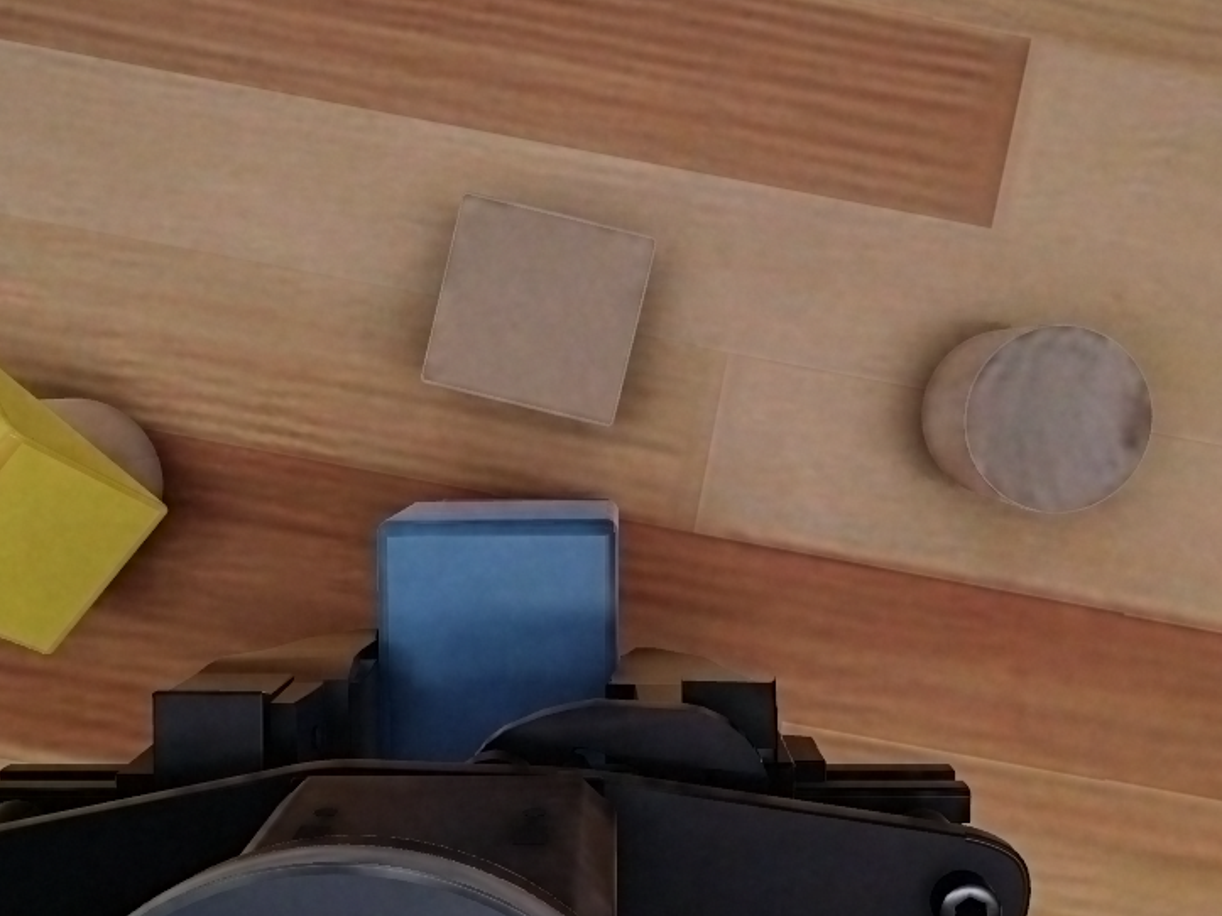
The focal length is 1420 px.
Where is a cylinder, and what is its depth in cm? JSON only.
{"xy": [1050, 396], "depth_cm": 21.1}
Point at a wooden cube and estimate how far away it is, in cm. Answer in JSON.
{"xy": [568, 327], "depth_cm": 21.2}
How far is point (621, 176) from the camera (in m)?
0.24
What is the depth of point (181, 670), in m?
0.25
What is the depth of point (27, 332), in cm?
24.1
